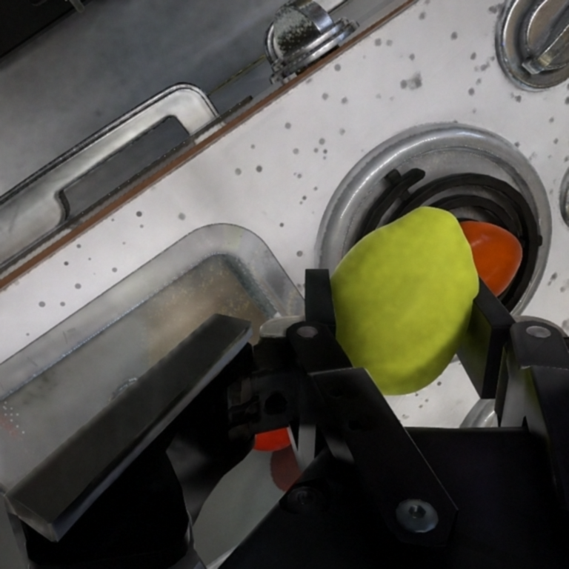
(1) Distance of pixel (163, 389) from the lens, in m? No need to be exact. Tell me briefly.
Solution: The z-distance from the camera to pixel (163, 389) is 0.10 m.
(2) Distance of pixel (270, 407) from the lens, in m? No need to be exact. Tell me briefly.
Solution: The z-distance from the camera to pixel (270, 407) is 0.13 m.
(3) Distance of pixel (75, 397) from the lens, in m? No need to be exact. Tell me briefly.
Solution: The z-distance from the camera to pixel (75, 397) is 0.35 m.
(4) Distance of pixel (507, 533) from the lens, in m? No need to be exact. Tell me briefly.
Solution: The z-distance from the camera to pixel (507, 533) is 0.07 m.
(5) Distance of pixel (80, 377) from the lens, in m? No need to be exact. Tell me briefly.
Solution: The z-distance from the camera to pixel (80, 377) is 0.34 m.
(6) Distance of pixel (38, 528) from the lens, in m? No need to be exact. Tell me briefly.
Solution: The z-distance from the camera to pixel (38, 528) is 0.07 m.
